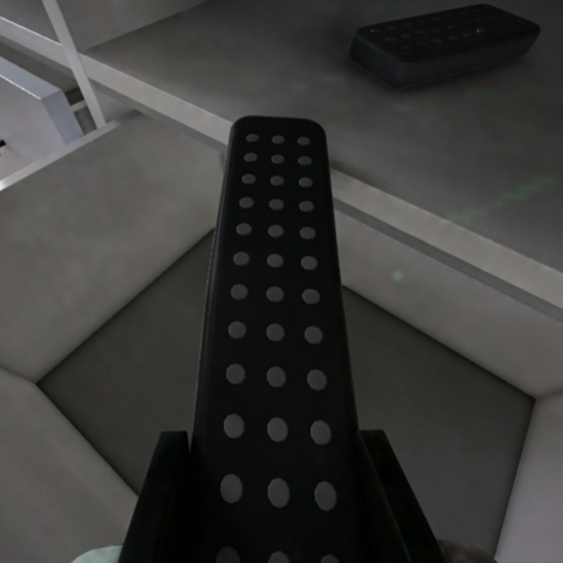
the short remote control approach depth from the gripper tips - 19.8 cm
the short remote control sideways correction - 13.7 cm right
